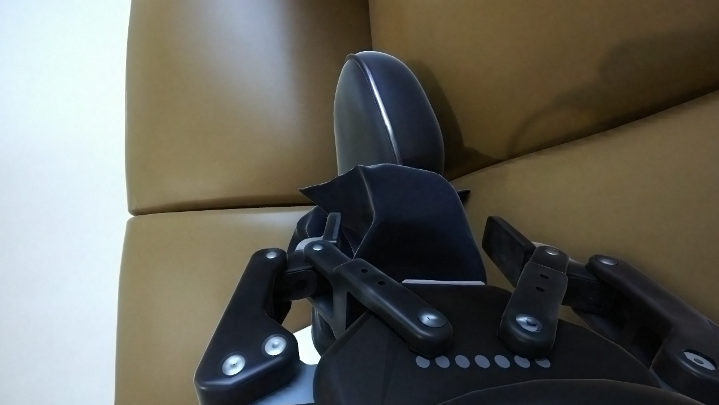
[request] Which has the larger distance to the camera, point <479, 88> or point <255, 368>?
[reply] It's point <479, 88>.
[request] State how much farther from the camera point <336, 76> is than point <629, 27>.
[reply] It's 0.344 metres farther away.
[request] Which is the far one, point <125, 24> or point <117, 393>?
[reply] That would be point <125, 24>.
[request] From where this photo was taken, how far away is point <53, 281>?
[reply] 0.482 metres or so.
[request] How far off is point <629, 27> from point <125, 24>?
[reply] It comes to 0.839 metres.
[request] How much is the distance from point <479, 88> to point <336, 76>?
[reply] 0.319 metres or so.
